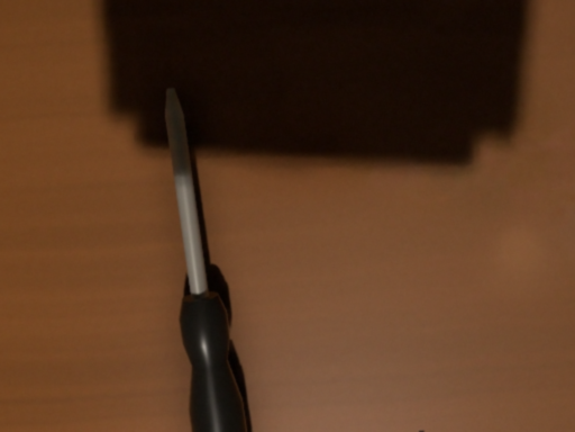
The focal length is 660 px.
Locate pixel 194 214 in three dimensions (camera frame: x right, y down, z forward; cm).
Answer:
(-2.5, 0.0, 17.6)

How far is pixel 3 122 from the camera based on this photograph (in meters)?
0.18

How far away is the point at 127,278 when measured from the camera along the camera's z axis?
0.19m

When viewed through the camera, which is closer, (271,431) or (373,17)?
(373,17)

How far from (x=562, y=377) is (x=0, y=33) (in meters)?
0.18

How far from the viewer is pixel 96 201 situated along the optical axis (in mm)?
185

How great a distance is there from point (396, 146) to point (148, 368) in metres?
0.10

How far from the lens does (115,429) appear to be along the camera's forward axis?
196 mm

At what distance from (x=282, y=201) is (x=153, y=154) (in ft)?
0.12

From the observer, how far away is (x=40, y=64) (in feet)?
0.59

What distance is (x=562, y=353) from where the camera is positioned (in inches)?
7.30

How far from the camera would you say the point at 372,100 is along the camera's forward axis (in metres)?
0.18

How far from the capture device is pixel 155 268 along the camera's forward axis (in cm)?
18.7

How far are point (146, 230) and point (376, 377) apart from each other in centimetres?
7.7

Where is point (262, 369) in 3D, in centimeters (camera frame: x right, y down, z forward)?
(-0.7, 4.4, 19.1)
